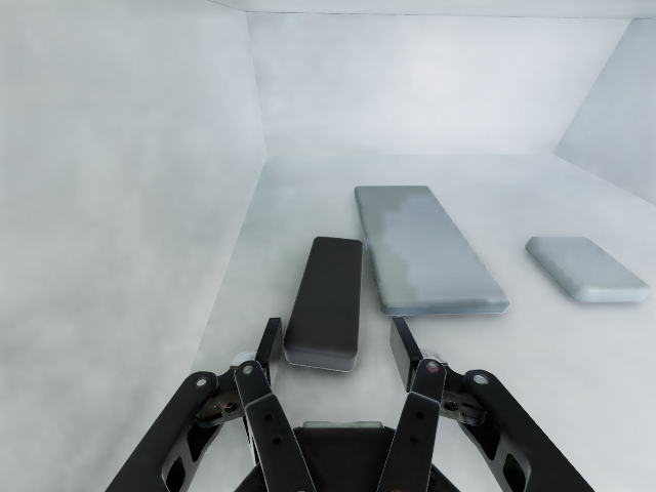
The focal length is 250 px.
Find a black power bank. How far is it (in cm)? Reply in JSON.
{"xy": [317, 338], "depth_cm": 14.9}
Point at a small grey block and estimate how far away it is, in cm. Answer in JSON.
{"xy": [606, 283], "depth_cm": 19.6}
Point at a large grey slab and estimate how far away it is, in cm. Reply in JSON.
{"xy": [416, 235], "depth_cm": 24.4}
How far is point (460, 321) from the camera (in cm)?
18.8
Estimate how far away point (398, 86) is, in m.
0.378
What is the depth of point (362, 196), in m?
0.302
